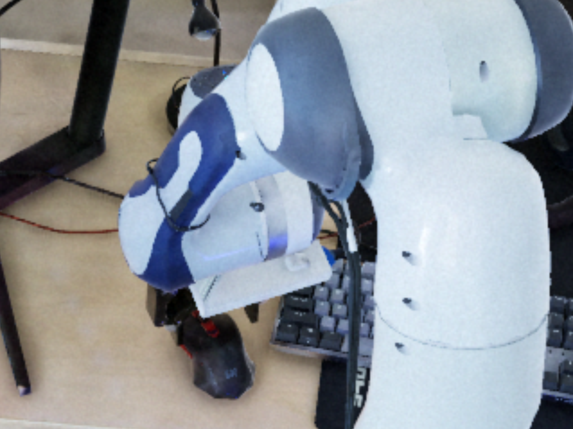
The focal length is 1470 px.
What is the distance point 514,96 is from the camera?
915 millimetres

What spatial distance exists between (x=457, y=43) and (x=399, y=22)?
1.47 inches

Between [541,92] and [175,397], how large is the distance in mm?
746

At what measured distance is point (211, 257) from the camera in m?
1.26

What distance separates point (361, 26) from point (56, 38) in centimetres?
108.6

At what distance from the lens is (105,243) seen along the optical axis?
1.70 m

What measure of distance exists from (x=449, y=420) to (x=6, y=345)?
0.78m

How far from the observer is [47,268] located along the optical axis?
1670 mm

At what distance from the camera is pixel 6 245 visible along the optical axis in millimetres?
1691

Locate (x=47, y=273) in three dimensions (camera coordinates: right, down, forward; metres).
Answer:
(-0.270, 0.067, 1.665)

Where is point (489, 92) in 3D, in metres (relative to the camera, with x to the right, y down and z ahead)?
(0.125, -0.075, 0.905)

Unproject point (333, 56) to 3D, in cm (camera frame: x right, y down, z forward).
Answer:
(2.8, -9.4, 87.6)

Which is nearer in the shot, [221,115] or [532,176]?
[532,176]

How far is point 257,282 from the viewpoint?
138.7 centimetres

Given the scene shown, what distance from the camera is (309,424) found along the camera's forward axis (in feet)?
5.07

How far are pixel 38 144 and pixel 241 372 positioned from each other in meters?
0.41

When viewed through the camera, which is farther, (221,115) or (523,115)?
(221,115)

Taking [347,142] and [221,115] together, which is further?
[221,115]

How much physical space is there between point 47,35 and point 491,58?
3.661 ft

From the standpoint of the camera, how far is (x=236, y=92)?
1102mm

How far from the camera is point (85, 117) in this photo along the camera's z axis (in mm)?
1749
